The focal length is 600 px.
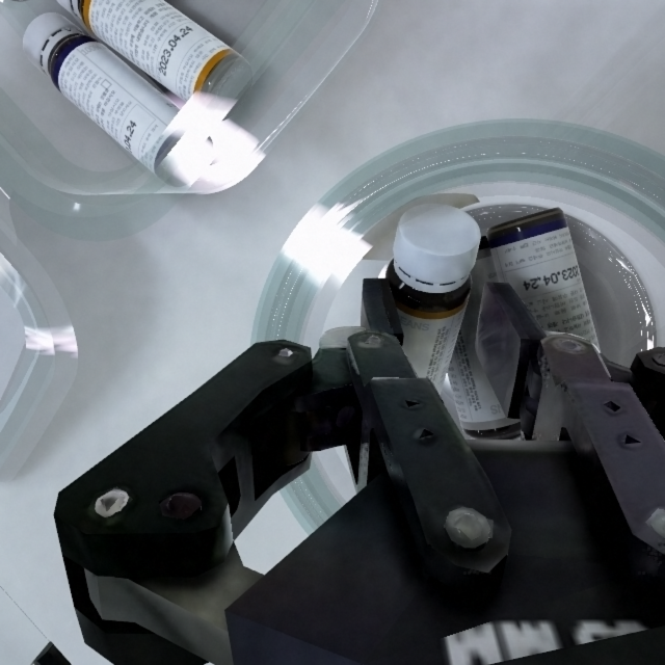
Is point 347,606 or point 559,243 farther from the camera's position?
point 559,243

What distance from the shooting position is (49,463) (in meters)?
0.28

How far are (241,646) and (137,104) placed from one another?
193 mm

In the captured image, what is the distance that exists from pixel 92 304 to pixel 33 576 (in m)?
0.14

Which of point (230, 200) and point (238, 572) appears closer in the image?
point (238, 572)

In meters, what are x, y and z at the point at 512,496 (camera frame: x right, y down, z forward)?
(0.026, 0.024, 0.088)

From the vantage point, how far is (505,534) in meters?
0.07

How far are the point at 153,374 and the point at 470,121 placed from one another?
0.526ft

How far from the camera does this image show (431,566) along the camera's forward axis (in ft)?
0.24

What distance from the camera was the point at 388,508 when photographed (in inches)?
3.39

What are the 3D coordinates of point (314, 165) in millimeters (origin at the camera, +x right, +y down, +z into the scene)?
(-7, -61, 221)

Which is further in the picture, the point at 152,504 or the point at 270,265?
the point at 270,265

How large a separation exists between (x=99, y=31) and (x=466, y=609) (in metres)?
0.22

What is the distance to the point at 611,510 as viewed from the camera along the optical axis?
80mm

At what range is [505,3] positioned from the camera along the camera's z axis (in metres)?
0.19

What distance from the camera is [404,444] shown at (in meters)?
0.09

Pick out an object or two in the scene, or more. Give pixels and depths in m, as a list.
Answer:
- white bottle (140, 113): 0.211 m

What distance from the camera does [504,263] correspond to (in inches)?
7.25
